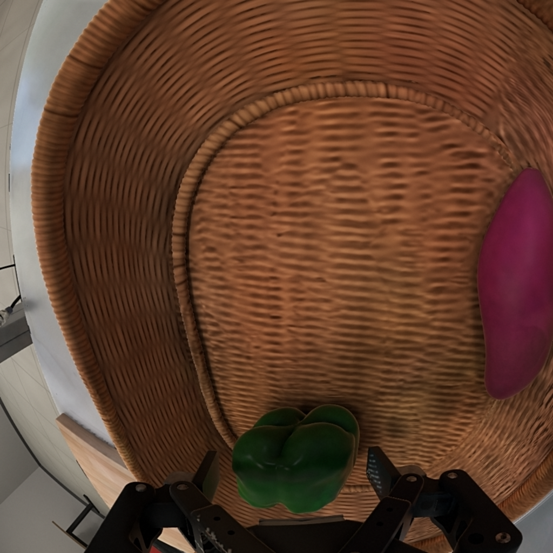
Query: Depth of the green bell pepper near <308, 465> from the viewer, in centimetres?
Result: Depth: 10.7 centimetres.
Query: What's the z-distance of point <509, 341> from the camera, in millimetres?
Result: Roughly 91 millimetres from the viewpoint.
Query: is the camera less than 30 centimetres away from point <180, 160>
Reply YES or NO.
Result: YES
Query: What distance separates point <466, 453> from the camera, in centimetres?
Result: 14.4 centimetres.
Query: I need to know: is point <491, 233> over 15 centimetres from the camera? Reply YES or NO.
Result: NO
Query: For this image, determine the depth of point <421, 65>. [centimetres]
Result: 8.5 centimetres from the camera.
